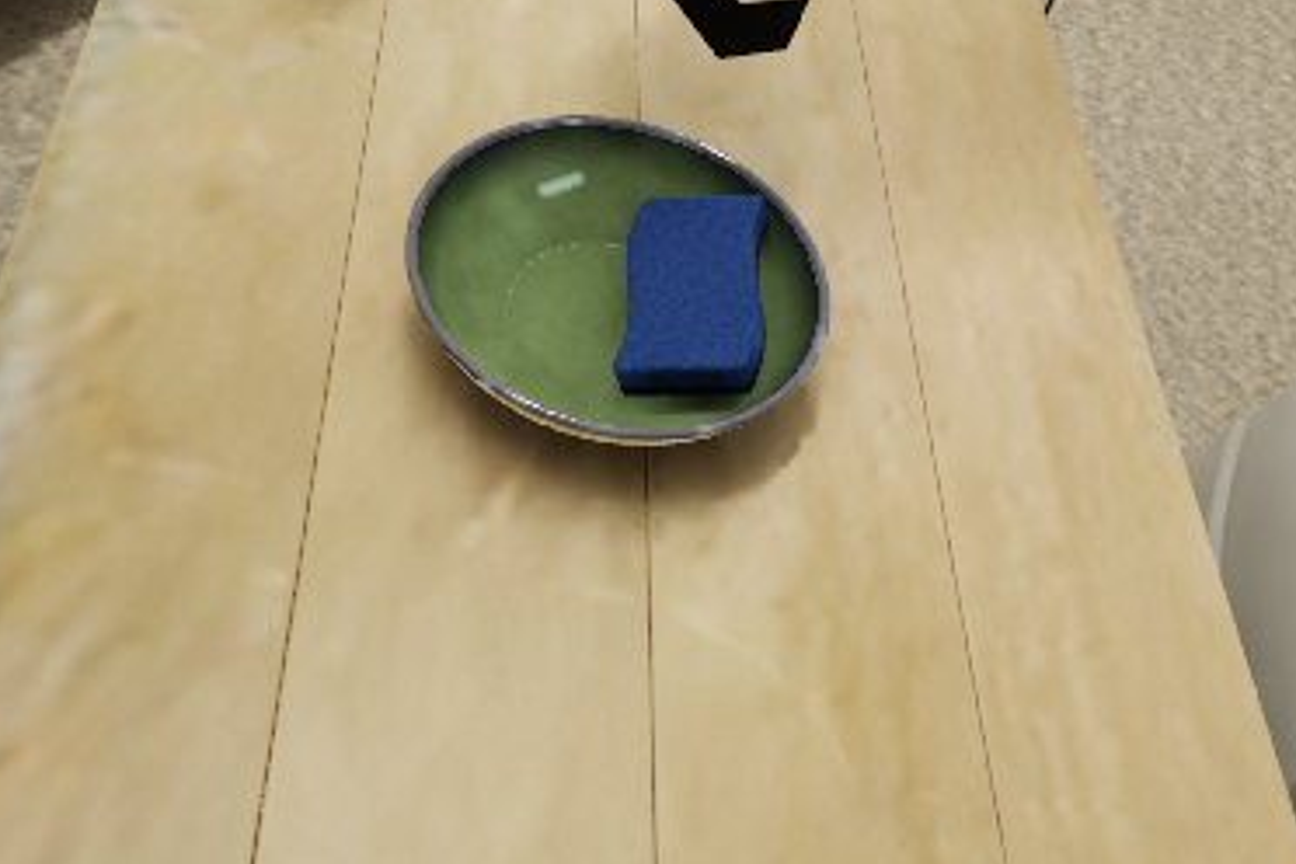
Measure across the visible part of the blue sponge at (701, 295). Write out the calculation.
Real size ≈ 6.7 cm
Endpoints: (627, 294), (758, 297)
Apparent size = sqrt((758 - 627)^2 + (297 - 294)^2) = 131 px
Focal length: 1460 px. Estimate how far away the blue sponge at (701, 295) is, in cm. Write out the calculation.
Distance from the camera = focal length * real size / apparent size = 1460 * 6.7 / 131 = 74.7 cm
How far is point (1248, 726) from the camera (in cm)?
69.7
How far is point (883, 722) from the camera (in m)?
0.645
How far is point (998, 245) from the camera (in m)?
0.875
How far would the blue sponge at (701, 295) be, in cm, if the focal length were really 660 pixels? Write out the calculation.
Distance from the camera = focal length * real size / apparent size = 660 * 6.7 / 131 = 33.8 cm
